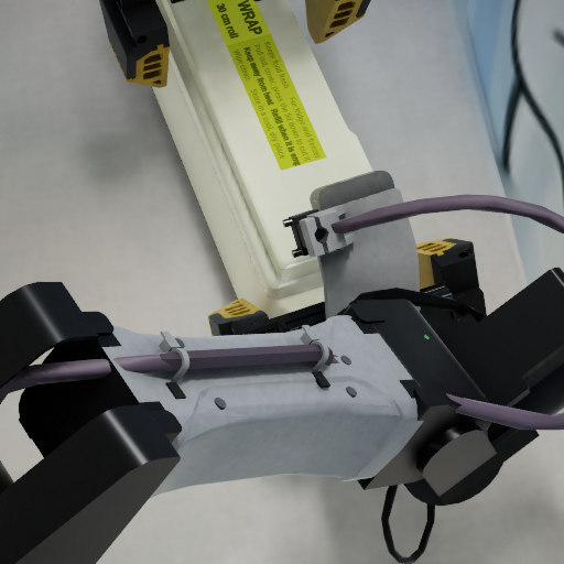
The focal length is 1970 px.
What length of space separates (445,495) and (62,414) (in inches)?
10.77

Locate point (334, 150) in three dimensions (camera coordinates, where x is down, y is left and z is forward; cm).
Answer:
(-7.6, -3.0, 113.5)

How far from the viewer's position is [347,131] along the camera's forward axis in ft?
3.746

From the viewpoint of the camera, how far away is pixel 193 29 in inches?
46.44

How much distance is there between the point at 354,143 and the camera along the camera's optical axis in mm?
1137

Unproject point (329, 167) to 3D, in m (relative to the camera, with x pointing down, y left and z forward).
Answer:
(-0.065, -0.027, 1.128)

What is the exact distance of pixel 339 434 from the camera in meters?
0.855

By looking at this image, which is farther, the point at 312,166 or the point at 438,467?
the point at 312,166

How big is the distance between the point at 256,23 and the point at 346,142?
0.333 feet

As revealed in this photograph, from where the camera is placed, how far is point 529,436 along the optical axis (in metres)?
0.985

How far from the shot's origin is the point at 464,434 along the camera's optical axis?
904 millimetres

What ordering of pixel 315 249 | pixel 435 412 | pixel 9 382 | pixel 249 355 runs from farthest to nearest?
pixel 315 249, pixel 435 412, pixel 249 355, pixel 9 382

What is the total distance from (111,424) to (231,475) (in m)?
0.112

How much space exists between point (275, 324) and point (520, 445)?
152 millimetres

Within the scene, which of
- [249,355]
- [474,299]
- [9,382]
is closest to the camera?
[9,382]

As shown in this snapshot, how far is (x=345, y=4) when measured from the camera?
115.7 cm

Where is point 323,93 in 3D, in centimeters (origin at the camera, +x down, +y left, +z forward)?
(-11.1, -2.4, 115.6)

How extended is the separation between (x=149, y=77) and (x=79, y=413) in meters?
0.420

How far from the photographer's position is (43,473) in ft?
2.391

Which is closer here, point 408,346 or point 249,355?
point 249,355

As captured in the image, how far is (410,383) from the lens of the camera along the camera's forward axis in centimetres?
88.1

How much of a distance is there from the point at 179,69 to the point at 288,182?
0.110m

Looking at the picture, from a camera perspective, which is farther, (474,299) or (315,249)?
(474,299)
